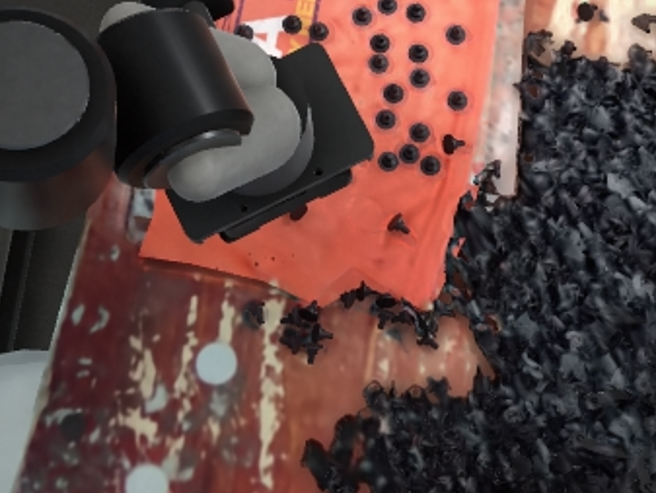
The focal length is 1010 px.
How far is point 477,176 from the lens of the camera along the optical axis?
68.3 cm

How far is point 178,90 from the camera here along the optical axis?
36.9cm

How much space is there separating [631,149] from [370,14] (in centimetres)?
20.3

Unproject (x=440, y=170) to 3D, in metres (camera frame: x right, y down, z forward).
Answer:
(0.076, -0.051, 0.683)

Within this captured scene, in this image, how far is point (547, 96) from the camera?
707mm

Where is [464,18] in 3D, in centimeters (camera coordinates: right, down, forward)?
(9.6, -16.0, 71.0)

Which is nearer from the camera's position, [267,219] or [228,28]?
[267,219]

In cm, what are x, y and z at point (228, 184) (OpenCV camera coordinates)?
(-3.9, -2.4, 39.4)

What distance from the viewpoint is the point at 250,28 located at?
69.9 centimetres

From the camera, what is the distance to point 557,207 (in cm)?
67.8

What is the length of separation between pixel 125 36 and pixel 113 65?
0.012m

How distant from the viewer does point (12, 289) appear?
1.319m

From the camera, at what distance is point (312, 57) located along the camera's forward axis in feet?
1.646

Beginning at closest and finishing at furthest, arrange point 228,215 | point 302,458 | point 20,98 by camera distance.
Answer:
1. point 20,98
2. point 228,215
3. point 302,458

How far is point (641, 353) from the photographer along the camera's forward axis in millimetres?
657

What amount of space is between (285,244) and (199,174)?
0.289 meters

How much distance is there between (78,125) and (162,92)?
45mm

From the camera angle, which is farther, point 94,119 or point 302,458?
point 302,458

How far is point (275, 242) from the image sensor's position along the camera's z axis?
668mm

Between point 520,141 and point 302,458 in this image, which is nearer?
point 302,458

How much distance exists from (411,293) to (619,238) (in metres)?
0.141

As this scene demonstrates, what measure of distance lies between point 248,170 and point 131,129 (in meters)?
0.054

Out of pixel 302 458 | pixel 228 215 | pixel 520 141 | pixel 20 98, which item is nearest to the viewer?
pixel 20 98
